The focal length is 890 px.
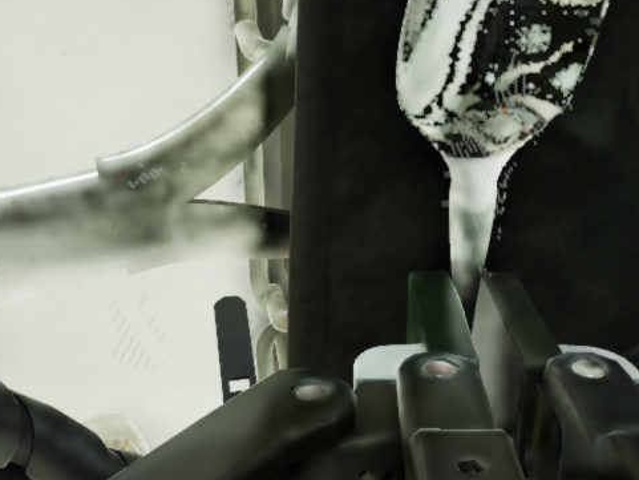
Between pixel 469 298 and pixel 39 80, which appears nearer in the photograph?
pixel 469 298

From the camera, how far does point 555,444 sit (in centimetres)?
12.5

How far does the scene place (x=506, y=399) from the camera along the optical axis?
0.471 feet

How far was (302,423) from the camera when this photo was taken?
11.1cm

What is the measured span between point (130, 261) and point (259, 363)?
0.18 metres

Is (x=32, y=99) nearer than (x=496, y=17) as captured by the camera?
No

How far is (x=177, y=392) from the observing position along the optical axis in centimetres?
36.8

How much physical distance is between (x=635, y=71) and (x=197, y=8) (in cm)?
15.5

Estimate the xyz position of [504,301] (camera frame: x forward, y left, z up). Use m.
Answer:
(0.153, -0.032, -0.011)

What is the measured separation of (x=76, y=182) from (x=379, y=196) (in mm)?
57

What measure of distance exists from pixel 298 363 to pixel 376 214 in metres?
0.04

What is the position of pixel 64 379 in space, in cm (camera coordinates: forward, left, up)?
(36.2, 10.3, -5.6)

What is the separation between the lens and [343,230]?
177mm

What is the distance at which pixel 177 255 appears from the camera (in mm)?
180

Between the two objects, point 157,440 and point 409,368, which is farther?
point 157,440

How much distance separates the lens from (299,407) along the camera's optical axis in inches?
4.51

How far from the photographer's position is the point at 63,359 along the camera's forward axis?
35.7 cm
